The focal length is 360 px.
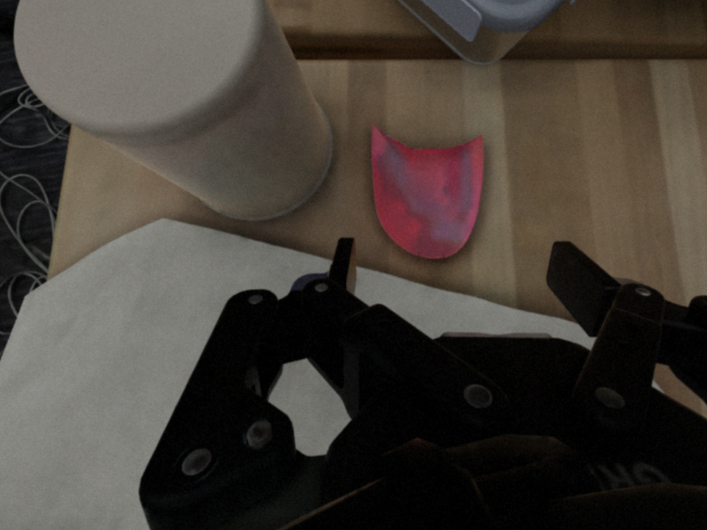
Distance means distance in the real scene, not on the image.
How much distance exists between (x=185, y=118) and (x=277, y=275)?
4.67 inches

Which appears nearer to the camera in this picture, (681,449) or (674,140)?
(681,449)

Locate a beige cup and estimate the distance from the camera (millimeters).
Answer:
(171, 82), 111 millimeters

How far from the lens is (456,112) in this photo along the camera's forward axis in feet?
0.726

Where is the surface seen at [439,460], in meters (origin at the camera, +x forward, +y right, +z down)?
(0.032, 0.008, 0.016)

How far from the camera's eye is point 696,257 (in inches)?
8.12

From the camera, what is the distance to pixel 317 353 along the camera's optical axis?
4.64 inches

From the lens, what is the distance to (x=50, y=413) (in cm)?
22.7

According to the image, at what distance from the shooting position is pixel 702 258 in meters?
0.206

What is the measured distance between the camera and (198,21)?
11.1cm

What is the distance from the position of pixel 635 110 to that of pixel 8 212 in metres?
1.708

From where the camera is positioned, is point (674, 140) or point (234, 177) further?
point (674, 140)

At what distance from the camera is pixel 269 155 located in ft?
0.518

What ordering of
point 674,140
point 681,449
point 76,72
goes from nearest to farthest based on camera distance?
point 681,449
point 76,72
point 674,140

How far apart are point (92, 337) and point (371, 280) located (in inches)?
6.33

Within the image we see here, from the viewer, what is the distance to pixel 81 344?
8.92 inches

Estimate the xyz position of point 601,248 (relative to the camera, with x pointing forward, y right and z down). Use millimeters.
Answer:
(212, 158, -12)

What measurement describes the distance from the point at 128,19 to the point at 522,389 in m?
0.157

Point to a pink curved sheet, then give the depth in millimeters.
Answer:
(413, 190), 220 millimeters
